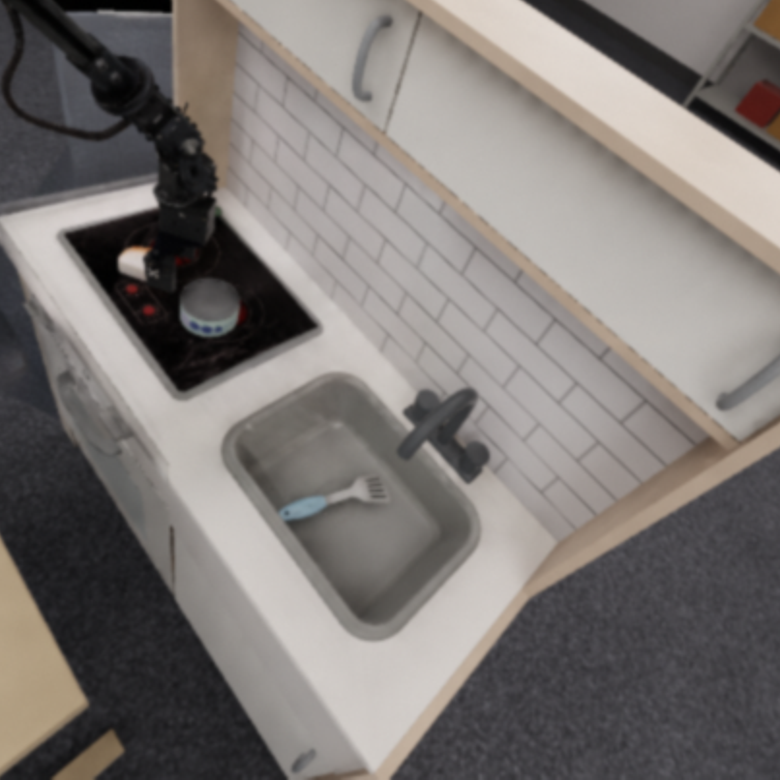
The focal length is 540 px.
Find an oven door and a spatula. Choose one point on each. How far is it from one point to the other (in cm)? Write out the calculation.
Oven door: at (142, 504), depth ≈ 72.0 cm
Spatula: at (302, 508), depth ≈ 57.7 cm
Offset in the image plane ≈ 24.8 cm
Depth offset = 72.0 - 57.7 = 14.3 cm
Total distance = √(offset in the image plane² + depth offset²) = √(24.8² + 14.3²) = 28.6 cm
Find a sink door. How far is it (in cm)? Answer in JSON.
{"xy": [190, 593], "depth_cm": 73.7}
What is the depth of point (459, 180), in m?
0.413
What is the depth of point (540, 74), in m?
0.311
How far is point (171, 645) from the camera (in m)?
0.857
